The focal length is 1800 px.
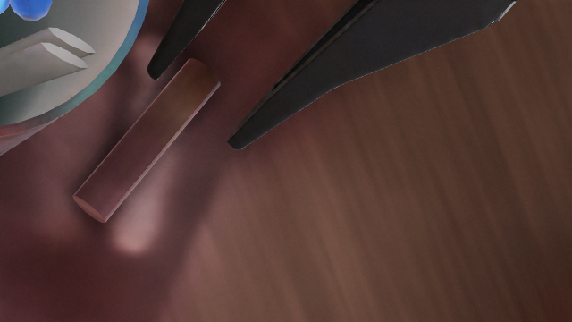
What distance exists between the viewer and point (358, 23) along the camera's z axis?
15.17 inches

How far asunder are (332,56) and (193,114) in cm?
5.5

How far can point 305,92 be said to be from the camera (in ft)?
1.314

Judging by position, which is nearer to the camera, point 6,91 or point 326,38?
point 6,91

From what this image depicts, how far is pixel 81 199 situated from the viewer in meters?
0.424

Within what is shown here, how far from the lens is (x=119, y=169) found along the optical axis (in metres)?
0.426

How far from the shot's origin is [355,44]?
0.388 m

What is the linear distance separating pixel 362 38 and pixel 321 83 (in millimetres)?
16

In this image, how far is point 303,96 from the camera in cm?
40.1

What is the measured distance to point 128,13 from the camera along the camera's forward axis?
11.91 inches

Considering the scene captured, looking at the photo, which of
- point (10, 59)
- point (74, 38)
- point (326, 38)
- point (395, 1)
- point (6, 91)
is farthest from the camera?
point (326, 38)

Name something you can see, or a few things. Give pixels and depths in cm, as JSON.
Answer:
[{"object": "thin brownish cylinder", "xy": [168, 106], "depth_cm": 43.2}]

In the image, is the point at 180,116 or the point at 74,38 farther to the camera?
the point at 180,116

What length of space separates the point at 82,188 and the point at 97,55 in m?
0.114

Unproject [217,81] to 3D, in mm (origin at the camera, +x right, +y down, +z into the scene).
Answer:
(-17, -19, 438)

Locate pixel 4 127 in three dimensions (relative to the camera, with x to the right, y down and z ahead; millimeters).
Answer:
(-45, -5, 288)

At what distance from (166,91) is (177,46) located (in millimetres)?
29

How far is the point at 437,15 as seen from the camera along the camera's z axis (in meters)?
0.377
